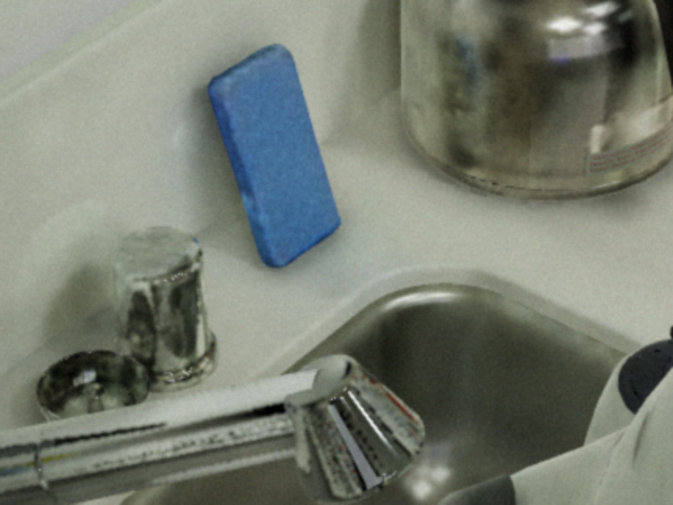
measured depth of the sink faucet spout - 97.9cm
est. length of the blue sponge - 10.8cm
